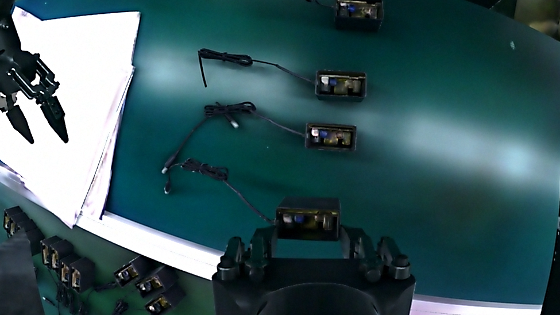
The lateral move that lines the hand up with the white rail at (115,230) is 27 centimeters to the left.
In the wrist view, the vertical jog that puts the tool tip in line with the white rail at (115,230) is 5 centimeters down.
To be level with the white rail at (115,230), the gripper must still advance 11 centimeters.
